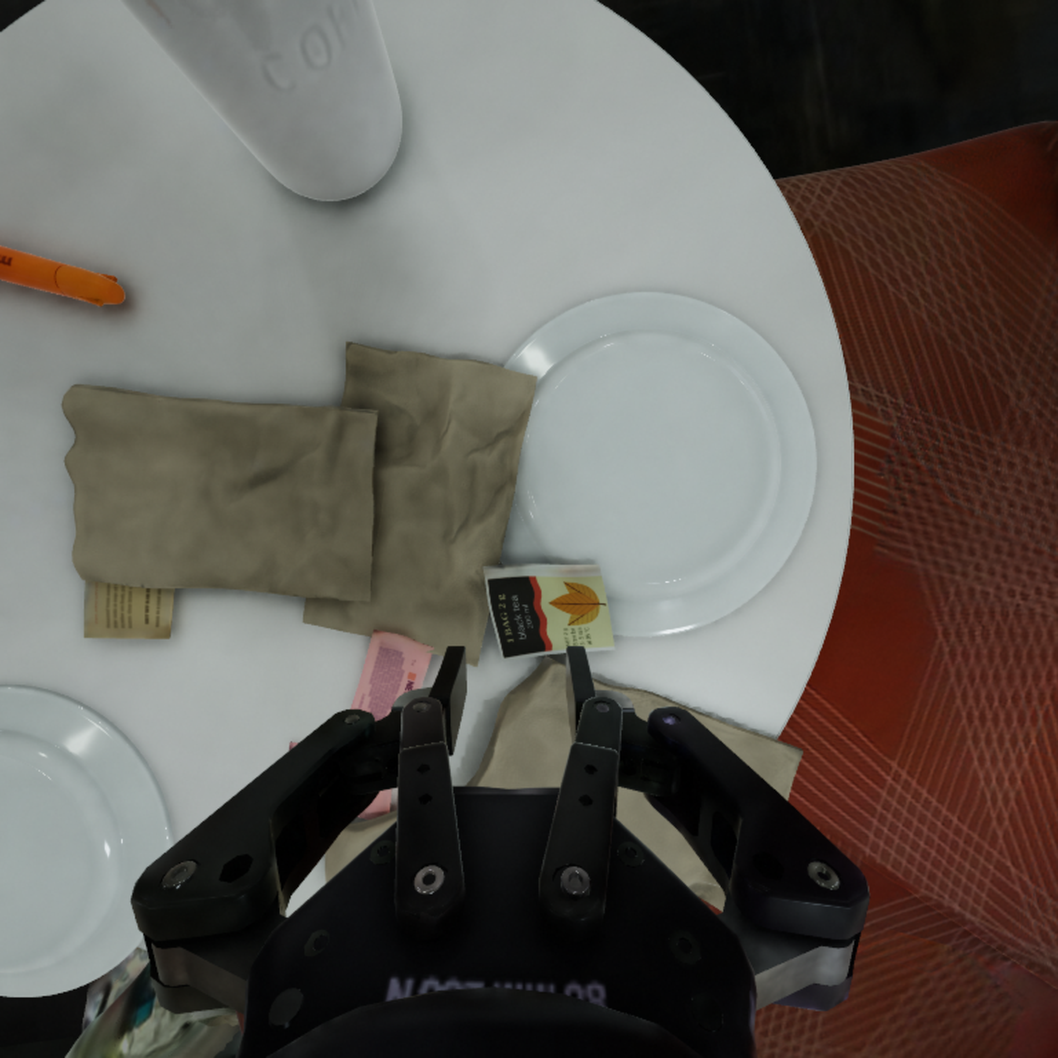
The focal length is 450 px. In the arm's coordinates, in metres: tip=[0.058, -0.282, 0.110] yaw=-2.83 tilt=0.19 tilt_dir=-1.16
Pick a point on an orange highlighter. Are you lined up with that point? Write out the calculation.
Orange highlighter: at (19, 263)
Spot straight below the gripper: (521, 626)
Offset right in the picture: about -0.264 m
Offset up in the picture: about 0.194 m
Picture right, in the arm's axes = (cos(yaw), sin(yaw)) = (cos(-2.83), sin(-2.83)) = (-0.952, -0.307)
Picture up, in the arm's axes = (-sin(yaw), cos(yaw)) = (0.307, -0.952)
Move = offset right * picture right + offset up * picture up = -0.264 * (-0.952, -0.307) + 0.194 * (0.307, -0.952) = (0.311, -0.104) m
Target = tip + move = (0.058, -0.282) + (0.311, -0.104) = (0.369, -0.386) m
Distance to move = sqrt(0.311^2 + (-0.104)^2) = 0.328 m
Lined up (within 0.02 m)? 0.328 >= 0.02, so no
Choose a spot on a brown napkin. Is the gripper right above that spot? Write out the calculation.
Brown napkin: at (419, 535)
Spot straight below the gripper: (521, 626)
Offset right in the picture: about -0.056 m
Offset up in the picture: about 0.051 m
Picture right, in the arm's axes = (cos(yaw), sin(yaw)) = (cos(-2.83), sin(-2.83)) = (-0.952, -0.307)
Picture up, in the arm's axes = (-sin(yaw), cos(yaw)) = (0.307, -0.952)
Move = offset right * picture right + offset up * picture up = -0.056 * (-0.952, -0.307) + 0.051 * (0.307, -0.952) = (0.069, -0.031) m
Target = tip + move = (0.058, -0.282) + (0.069, -0.031) = (0.127, -0.313) m
Distance to move = sqrt(0.069^2 + (-0.031)^2) = 0.076 m
Lined up (within 0.02 m)? 0.076 >= 0.02, so no
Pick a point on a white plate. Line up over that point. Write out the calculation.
White plate: at (613, 449)
Spot straight below the gripper: (521, 626)
Offset right in the picture: about 0.049 m
Offset up in the picture: about 0.096 m
Picture right, in the arm's axes = (cos(yaw), sin(yaw)) = (cos(-2.83), sin(-2.83)) = (-0.952, -0.307)
Picture up, in the arm's axes = (-sin(yaw), cos(yaw)) = (0.307, -0.952)
Move = offset right * picture right + offset up * picture up = 0.049 * (-0.952, -0.307) + 0.096 * (0.307, -0.952) = (-0.017, -0.106) m
Target = tip + move = (0.058, -0.282) + (-0.017, -0.106) = (0.041, -0.388) m
Distance to move = sqrt((-0.017)^2 + (-0.106)^2) = 0.107 m
Already lined up (within 0.02 m)? 0.107 >= 0.02, so no
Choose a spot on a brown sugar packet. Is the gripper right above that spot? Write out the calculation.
Brown sugar packet: at (143, 617)
Spot straight below the gripper: (521, 626)
Offset right in the picture: about -0.214 m
Offset up in the picture: about 0.004 m
Picture right, in the arm's axes = (cos(yaw), sin(yaw)) = (cos(-2.83), sin(-2.83)) = (-0.952, -0.307)
Picture up, in the arm's axes = (-sin(yaw), cos(yaw)) = (0.307, -0.952)
Move = offset right * picture right + offset up * picture up = -0.214 * (-0.952, -0.307) + 0.004 * (0.307, -0.952) = (0.205, 0.062) m
Target = tip + move = (0.058, -0.282) + (0.205, 0.062) = (0.263, -0.220) m
Distance to move = sqrt(0.205^2 + 0.062^2) = 0.214 m
Lined up (within 0.02 m)? 0.214 >= 0.02, so no
